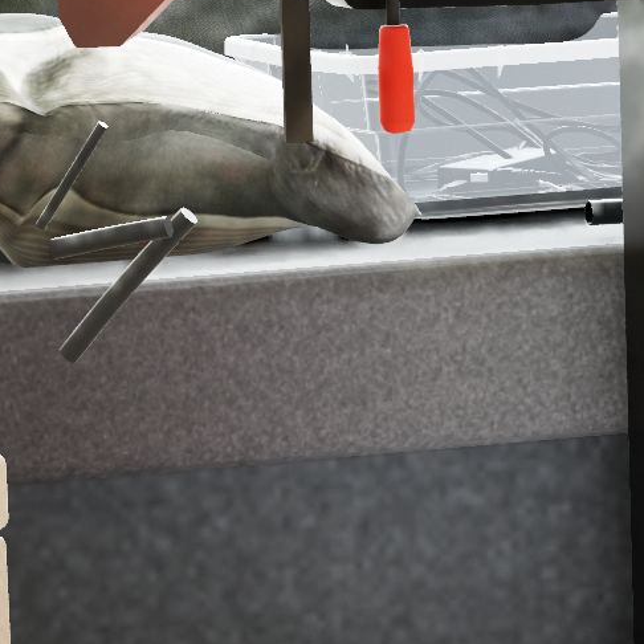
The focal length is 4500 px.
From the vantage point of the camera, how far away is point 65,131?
130.94 inches

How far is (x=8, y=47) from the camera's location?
3354 millimetres

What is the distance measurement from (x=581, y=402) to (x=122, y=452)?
34.5cm

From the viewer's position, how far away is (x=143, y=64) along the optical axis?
3382mm

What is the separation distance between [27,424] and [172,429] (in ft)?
0.35

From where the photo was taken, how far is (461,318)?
3.26m

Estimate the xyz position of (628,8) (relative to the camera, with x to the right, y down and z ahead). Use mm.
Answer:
(221, -225, 3231)

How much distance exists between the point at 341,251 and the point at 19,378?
31.8cm

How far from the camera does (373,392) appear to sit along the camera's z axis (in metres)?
3.25

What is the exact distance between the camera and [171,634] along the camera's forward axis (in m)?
3.29

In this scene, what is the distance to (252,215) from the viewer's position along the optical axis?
11.178ft

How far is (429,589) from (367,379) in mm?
187

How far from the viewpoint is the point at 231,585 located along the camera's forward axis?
3295mm

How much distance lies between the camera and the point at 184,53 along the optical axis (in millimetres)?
3430

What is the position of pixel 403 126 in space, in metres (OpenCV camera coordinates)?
(0.057, -0.136, 3.129)

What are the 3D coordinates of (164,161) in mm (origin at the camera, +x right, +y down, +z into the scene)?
(-117, -120, 3365)

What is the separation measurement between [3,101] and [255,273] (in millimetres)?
234

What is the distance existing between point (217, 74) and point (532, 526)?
16.56 inches
